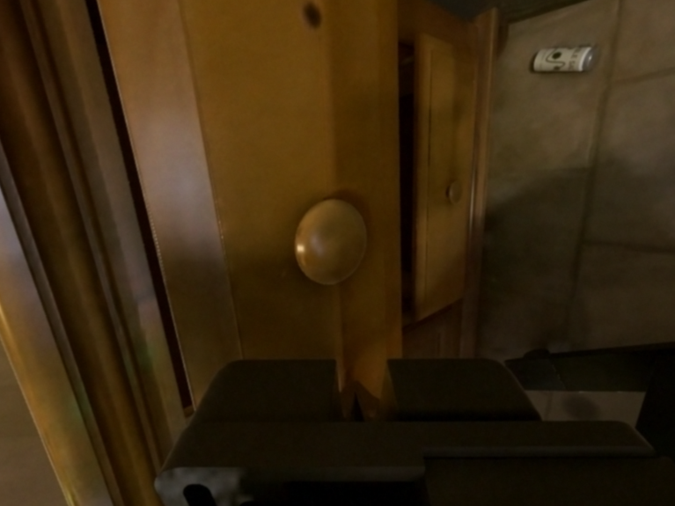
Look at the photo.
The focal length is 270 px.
### For this image, determine the depth of the white cylindrical container seen at (560, 60). In millimetres, please.
524 mm

### For this image, determine the depth of the surface at (623, 205). In millimetres, please.
519 mm

### For this image, determine the depth of the surface at (55, 115). In millimetres, please.
244 mm

